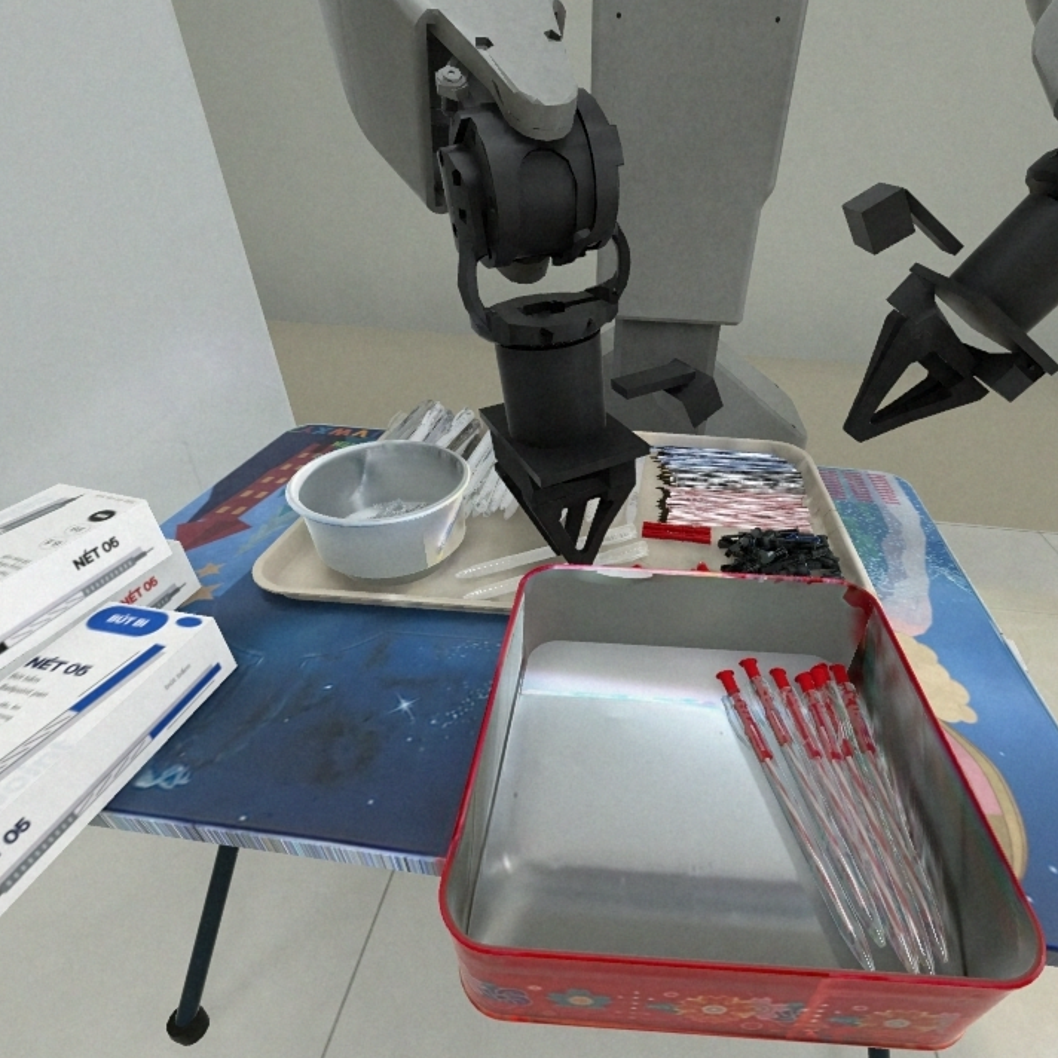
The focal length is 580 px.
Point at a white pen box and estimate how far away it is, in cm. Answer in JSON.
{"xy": [36, 776], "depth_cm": 23.5}
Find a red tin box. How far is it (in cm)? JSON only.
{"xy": [651, 843], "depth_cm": 25.6}
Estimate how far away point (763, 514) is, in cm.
47.6
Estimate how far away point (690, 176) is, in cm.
56.9
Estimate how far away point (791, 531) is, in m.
0.438
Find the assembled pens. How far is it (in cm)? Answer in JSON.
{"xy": [853, 712], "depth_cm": 30.8}
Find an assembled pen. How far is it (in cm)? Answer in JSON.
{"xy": [835, 764], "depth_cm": 27.6}
